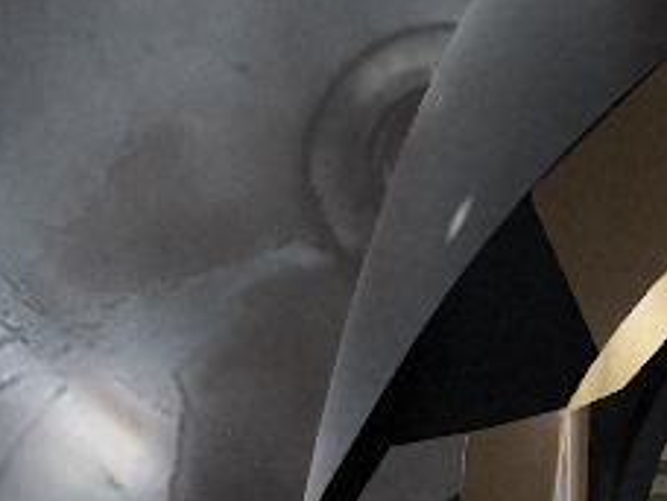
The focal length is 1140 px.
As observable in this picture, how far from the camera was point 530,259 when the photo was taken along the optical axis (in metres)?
0.088

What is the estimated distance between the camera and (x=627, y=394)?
118 millimetres

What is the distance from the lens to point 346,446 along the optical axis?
3.86 inches

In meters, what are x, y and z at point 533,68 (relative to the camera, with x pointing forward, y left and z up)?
(0.107, -0.019, 0.017)

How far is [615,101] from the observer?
0.082m

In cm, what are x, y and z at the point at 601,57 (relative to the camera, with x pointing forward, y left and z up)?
(9.2, -2.2, 1.6)

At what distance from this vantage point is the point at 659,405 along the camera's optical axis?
0.097m

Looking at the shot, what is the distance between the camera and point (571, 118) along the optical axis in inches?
3.46

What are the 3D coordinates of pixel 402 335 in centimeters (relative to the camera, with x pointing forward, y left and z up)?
(9.7, -0.6, -0.7)

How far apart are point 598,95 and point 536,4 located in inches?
1.61

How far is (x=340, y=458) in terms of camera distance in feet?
0.322

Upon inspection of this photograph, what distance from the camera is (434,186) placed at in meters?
0.117

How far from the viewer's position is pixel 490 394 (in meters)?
0.093
